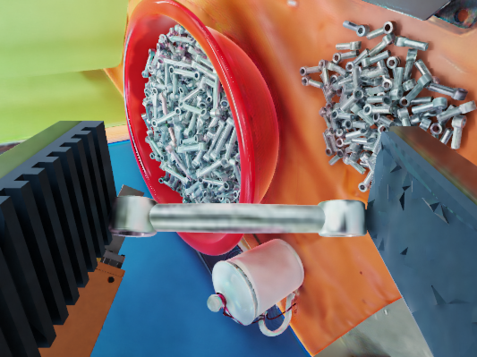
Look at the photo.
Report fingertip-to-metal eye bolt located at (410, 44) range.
277 millimetres
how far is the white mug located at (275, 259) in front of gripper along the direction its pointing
315 millimetres
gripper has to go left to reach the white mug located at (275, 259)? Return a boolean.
false
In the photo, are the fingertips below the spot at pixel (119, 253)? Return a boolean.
false
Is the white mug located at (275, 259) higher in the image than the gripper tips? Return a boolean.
false
